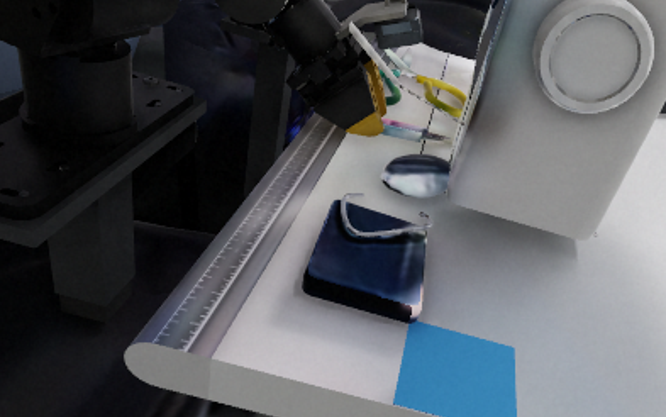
What is the depth value of the handwheel near [610, 43] (centimetres)? 32.1cm
Measure how far pixel [46, 156] and the dark blue square case near [392, 277] are from each other. Use centimetres. 23.1cm
How far apart are the handwheel near [610, 43] and pixel [283, 124] in real space, point to point (centimetres)? 60.2cm
Tell me how far into the scene the dark blue square case near [392, 277] sits, measured from the camera. Use centimetres. 36.1cm
Looking at this photo, what's the depth of pixel [632, 129] (centimetres)? 36.6cm
